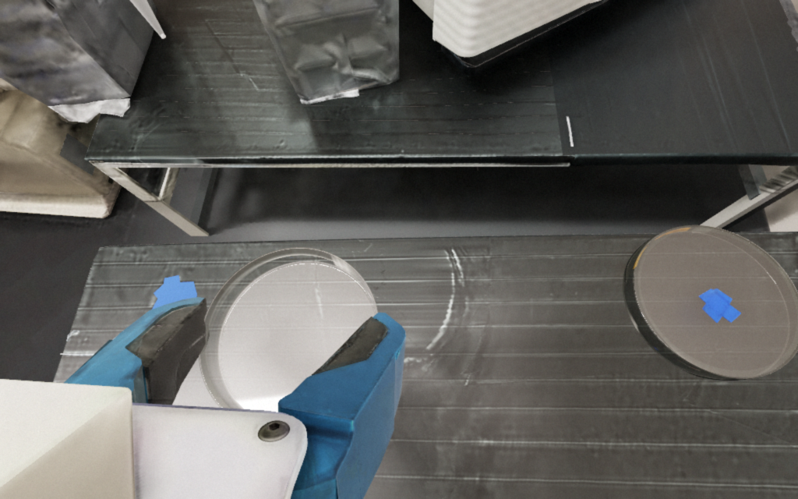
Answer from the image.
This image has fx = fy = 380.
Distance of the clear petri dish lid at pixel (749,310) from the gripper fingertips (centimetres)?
25.8
